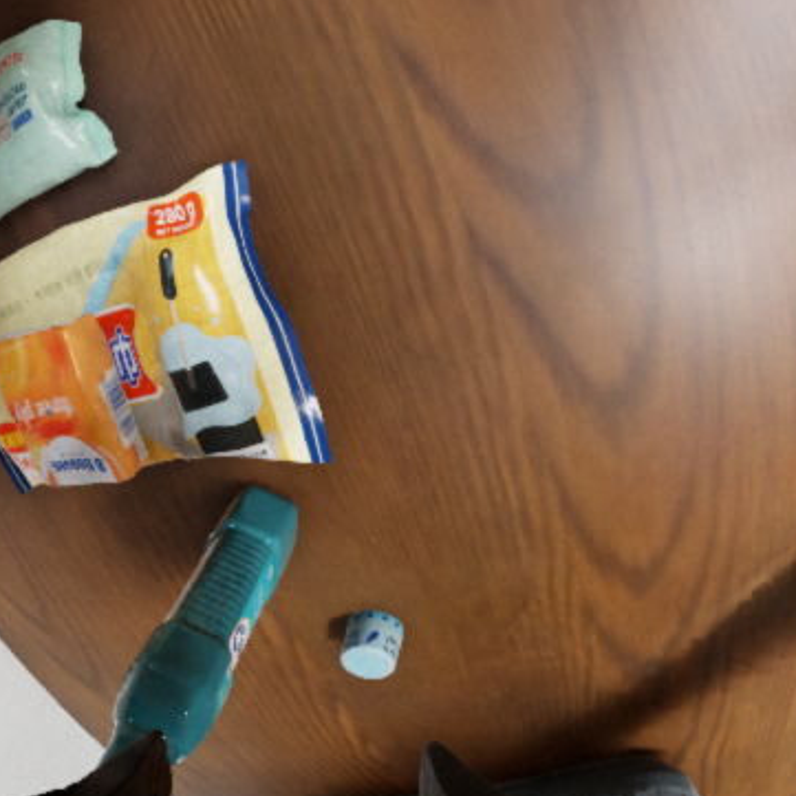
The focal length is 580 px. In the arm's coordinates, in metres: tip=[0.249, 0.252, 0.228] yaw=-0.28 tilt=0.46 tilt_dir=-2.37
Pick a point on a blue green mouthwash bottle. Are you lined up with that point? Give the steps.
Blue green mouthwash bottle: at (206, 620)
Where the gripper would land: (405, 401)
Gap right in the image ≈ -0.064 m
Gap up in the image ≈ -0.061 m
Image right, in the arm's axes = (cos(yaw), sin(yaw)) = (cos(-0.28), sin(-0.28)) = (0.961, -0.276)
Image up, in the arm's axes = (-sin(yaw), cos(yaw)) = (0.276, 0.961)
Move = gap right × image right + gap up × image up = -0.064 × (0.961, -0.276) + (-0.061) × (0.276, 0.961) = (-0.078, -0.041) m
New position = tip + move = (0.249, 0.252) + (-0.078, -0.041) = (0.171, 0.211) m
Distance to move = √((-0.078)² + (-0.041)²) = 0.088 m
Lined up (within 0.02 m)? 0.088 ≥ 0.02, so no
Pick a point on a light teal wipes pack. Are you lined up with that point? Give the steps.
Light teal wipes pack: at (34, 98)
Where the gripper would land: (405, 401)
Gap right in the image ≈ -0.158 m
Gap up in the image ≈ 0.140 m
Image right, in the arm's axes = (cos(yaw), sin(yaw)) = (cos(-0.28), sin(-0.28)) = (0.961, -0.276)
Image up, in the arm's axes = (-sin(yaw), cos(yaw)) = (0.276, 0.961)
Move = gap right × image right + gap up × image up = -0.158 × (0.961, -0.276) + 0.140 × (0.276, 0.961) = (-0.113, 0.178) m
New position = tip + move = (0.249, 0.252) + (-0.113, 0.178) = (0.136, 0.430) m
Distance to move = √((-0.113)² + 0.178²) = 0.211 m
Lined up (within 0.02 m)? 0.211 ≥ 0.02, so no
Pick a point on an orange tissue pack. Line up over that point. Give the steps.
Orange tissue pack: at (80, 380)
Where the gripper would land: (405, 401)
Gap right in the image ≈ -0.121 m
Gap up in the image ≈ 0.028 m
Image right, in the arm's axes = (cos(yaw), sin(yaw)) = (cos(-0.28), sin(-0.28)) = (0.961, -0.276)
Image up, in the arm's axes = (-sin(yaw), cos(yaw)) = (0.276, 0.961)
Move = gap right × image right + gap up × image up = -0.121 × (0.961, -0.276) + 0.028 × (0.276, 0.961) = (-0.109, 0.060) m
New position = tip + move = (0.249, 0.252) + (-0.109, 0.060) = (0.140, 0.312) m
Distance to move = √((-0.109)² + 0.060²) = 0.124 m
Lined up already (within 0.02 m)? 0.124 ≥ 0.02, so no
